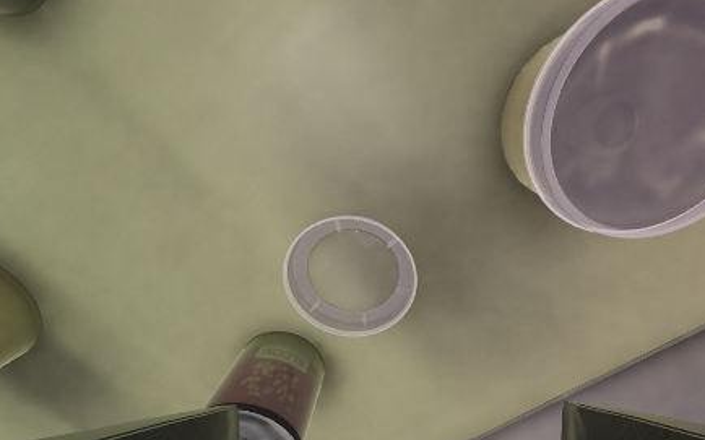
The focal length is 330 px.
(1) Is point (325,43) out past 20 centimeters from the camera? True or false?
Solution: false
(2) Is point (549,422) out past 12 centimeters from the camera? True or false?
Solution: true
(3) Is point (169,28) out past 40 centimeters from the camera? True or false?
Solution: false
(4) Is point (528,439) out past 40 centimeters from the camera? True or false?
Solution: false
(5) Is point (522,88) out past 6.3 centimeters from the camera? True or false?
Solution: true
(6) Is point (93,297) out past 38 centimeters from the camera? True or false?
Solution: false
